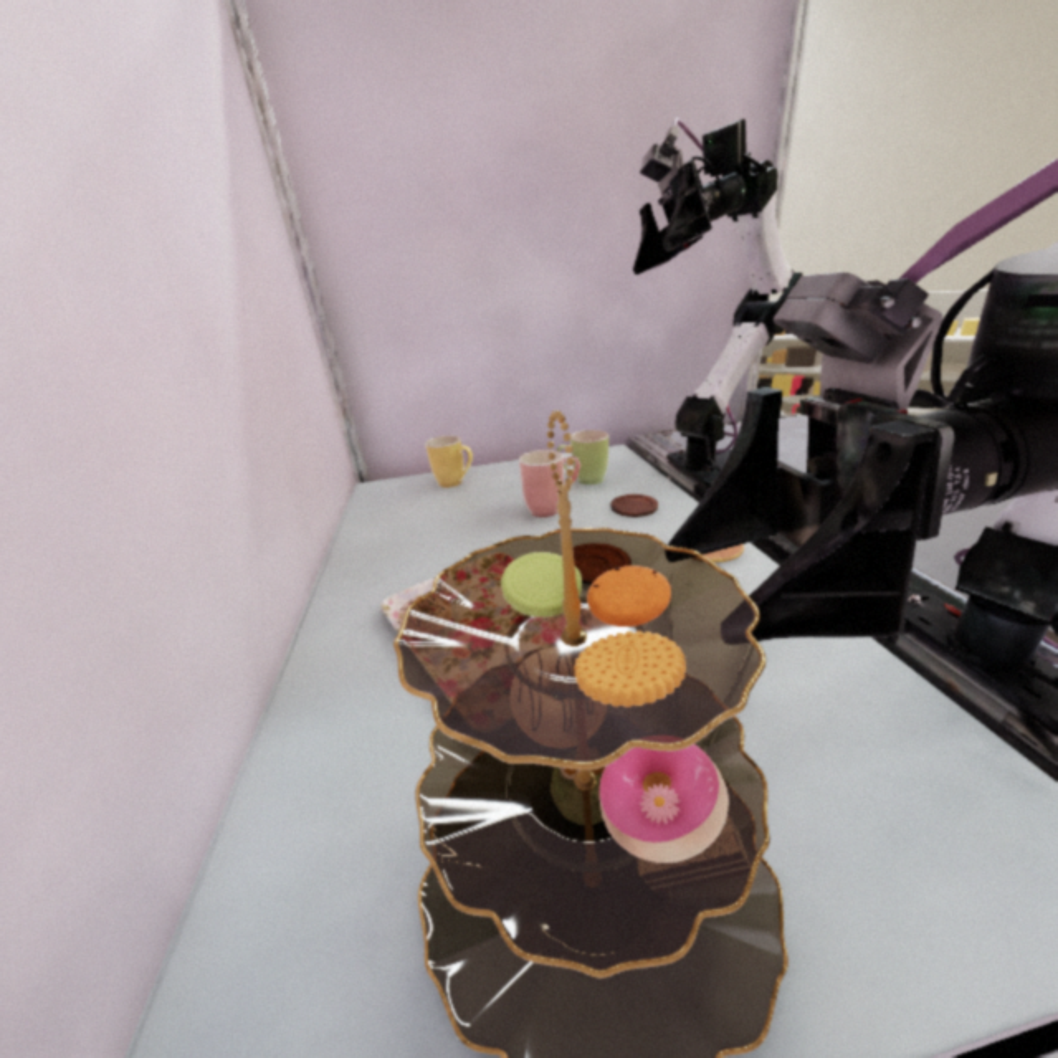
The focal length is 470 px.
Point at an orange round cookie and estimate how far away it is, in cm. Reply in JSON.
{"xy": [624, 594], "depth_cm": 25.2}
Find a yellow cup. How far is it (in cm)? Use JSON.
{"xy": [443, 458], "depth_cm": 104.8}
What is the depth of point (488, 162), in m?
0.972
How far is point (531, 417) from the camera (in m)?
1.229
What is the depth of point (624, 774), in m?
0.270
